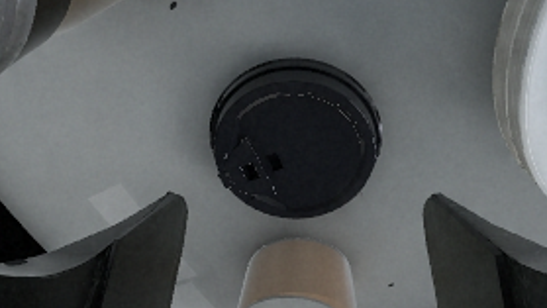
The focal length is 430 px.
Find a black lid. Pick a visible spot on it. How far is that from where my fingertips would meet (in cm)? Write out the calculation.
Where the fingertips would meet: pixel (302, 192), depth ≈ 14.3 cm
Black lid: pixel (287, 146), depth ≈ 20.9 cm
Forward = object depth − fingertip depth = 20.9 − 14.3 = 6.6 cm
Right of the fingertips ≈ -0.3 cm
Down from the fingertips ≈ -1.5 cm
Distance = √(forward² + right² + down²) = √(6.6² + (-0.3)² + (-1.5)²) = 6.8 cm
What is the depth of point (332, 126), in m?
0.202
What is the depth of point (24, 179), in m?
0.255
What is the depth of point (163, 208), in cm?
12.8
